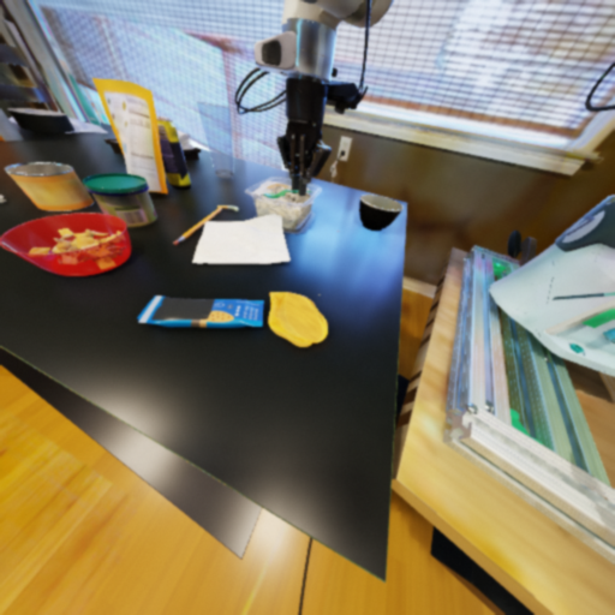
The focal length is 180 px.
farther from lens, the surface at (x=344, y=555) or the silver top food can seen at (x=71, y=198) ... the silver top food can seen at (x=71, y=198)
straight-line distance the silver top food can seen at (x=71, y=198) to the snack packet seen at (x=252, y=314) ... 0.467 metres
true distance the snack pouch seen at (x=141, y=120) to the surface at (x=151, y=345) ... 0.496 metres
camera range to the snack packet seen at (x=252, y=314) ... 0.239 metres
